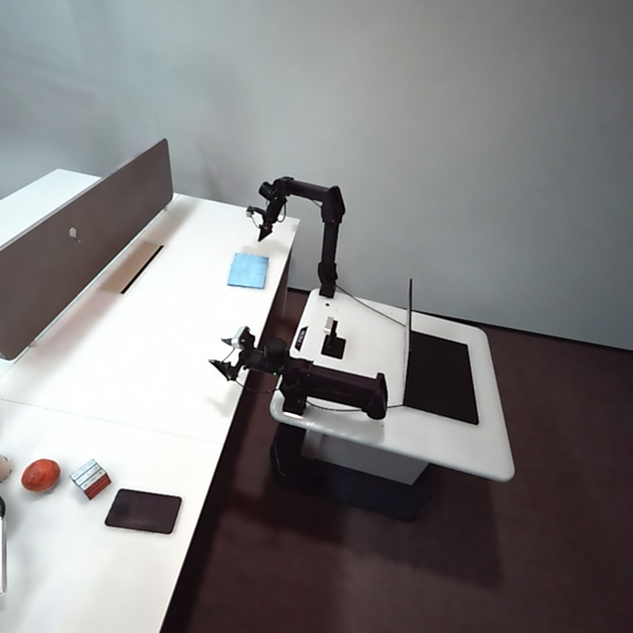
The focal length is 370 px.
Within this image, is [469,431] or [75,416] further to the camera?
[469,431]

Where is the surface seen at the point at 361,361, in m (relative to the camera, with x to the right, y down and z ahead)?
(0.168, 0.168, 1.369)

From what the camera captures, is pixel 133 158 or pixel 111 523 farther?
pixel 133 158

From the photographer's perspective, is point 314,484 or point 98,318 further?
point 314,484

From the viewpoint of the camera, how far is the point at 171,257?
1650 mm

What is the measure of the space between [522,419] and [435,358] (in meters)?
1.265

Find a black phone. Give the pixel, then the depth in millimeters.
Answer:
(143, 505), 898 millimeters

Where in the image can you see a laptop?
(424, 371)

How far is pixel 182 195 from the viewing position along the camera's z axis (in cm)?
207.9

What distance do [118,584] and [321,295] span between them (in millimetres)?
1142

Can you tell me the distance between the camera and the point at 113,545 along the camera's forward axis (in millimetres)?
839

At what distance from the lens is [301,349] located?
4.476ft

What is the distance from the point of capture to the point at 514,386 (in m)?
2.455

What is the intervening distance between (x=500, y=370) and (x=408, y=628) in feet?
5.499

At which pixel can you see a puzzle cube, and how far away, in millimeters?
[96, 482], 878 millimeters

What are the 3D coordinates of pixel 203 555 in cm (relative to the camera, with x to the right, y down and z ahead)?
(-46.0, 96.8, 148.6)

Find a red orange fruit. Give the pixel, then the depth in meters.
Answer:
[42,474], 0.861 meters

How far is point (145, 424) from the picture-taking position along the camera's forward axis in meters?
1.061

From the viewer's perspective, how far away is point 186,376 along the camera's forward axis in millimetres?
1203

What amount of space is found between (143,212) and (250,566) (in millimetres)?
1607

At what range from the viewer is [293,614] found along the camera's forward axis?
4.574 ft
